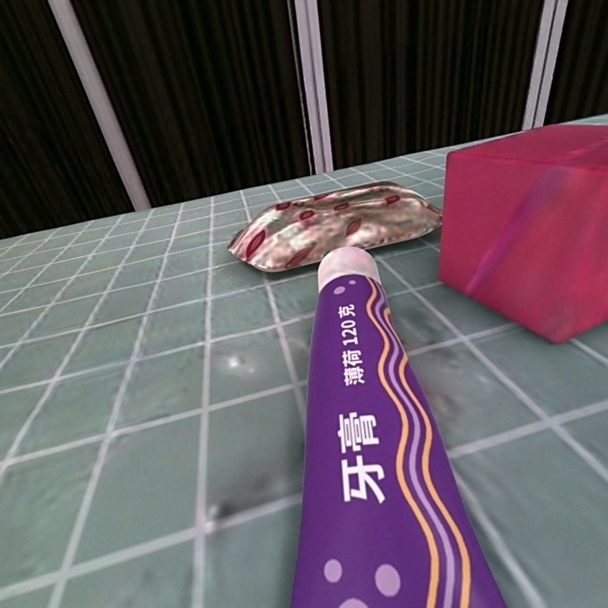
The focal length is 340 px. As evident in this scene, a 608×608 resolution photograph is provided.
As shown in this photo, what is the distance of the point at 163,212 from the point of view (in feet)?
1.428

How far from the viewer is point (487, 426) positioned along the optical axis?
0.387ft

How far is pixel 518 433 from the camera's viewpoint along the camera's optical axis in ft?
0.373

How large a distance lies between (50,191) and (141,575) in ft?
2.604

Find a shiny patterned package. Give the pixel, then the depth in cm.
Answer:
(298, 239), 22.5 cm

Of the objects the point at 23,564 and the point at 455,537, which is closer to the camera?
the point at 455,537

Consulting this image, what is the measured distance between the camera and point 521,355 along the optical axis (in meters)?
0.143

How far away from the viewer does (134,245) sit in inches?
13.53

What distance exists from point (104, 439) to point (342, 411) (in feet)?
0.327

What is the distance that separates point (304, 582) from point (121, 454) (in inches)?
3.44

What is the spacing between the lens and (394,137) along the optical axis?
2.630 ft

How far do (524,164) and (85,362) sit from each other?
0.225 meters

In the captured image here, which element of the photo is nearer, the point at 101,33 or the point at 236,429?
the point at 236,429

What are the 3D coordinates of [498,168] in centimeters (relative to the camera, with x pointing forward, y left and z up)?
(14.0, -8.0, 5.6)

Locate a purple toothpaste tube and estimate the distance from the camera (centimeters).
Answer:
[382, 416], 10.2 centimeters

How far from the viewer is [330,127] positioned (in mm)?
775

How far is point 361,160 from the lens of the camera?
2.689ft

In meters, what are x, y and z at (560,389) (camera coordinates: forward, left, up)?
(0.126, -0.094, -0.032)

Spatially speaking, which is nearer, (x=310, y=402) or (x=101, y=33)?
(x=310, y=402)
